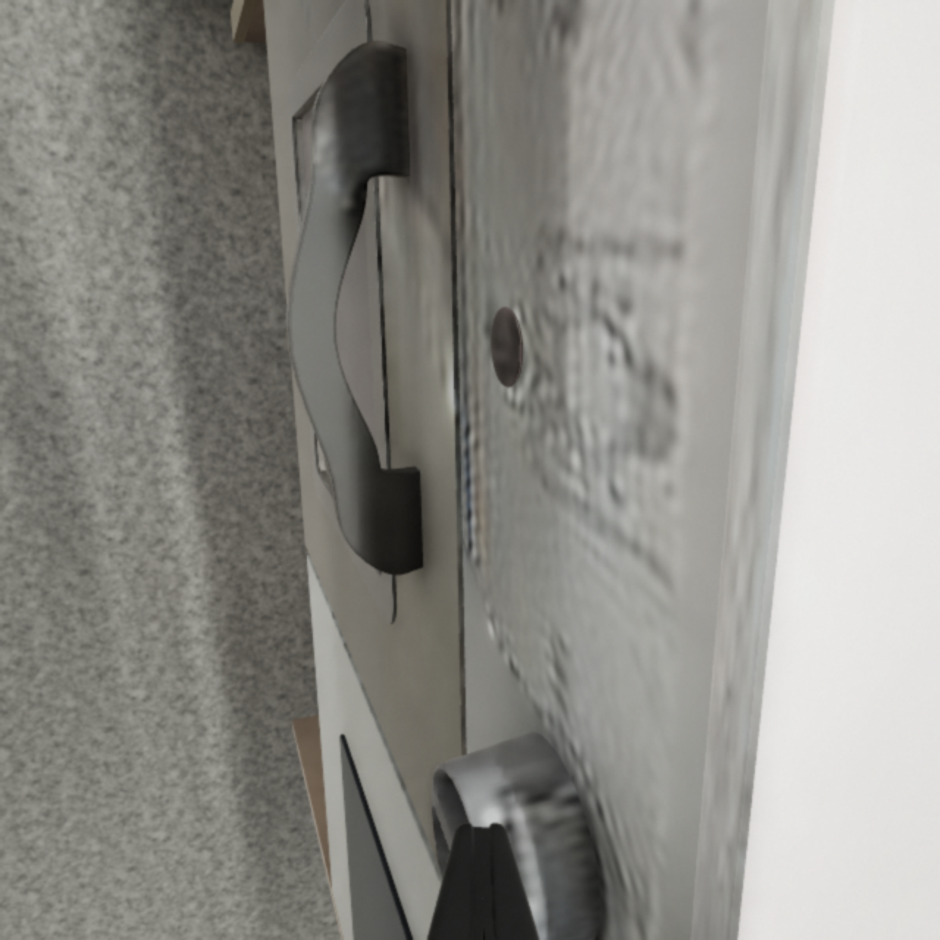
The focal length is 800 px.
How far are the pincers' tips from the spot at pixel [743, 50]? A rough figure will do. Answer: The gap from the gripper tips to the spot at pixel [743, 50] is around 10 cm.
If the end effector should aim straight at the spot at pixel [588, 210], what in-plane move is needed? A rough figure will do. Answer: You point straight at the spot at pixel [588, 210] after moving 2 cm right and 8 cm up.
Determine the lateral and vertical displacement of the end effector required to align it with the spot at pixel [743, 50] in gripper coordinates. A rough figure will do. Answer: In the gripper's own frame, pointing the fingers straight at the spot at pixel [743, 50] calls for a shift of 3 cm right and 9 cm up.
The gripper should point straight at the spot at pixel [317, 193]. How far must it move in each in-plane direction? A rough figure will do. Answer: For the TCP to aim directly at the spot at pixel [317, 193], the required in-plane correction is 4 cm left and 8 cm up.
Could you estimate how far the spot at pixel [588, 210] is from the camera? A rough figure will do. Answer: The spot at pixel [588, 210] appears at a camera distance of 12 cm.
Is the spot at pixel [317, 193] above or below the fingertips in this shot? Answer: The spot at pixel [317, 193] appears above the fingertips in the shot.
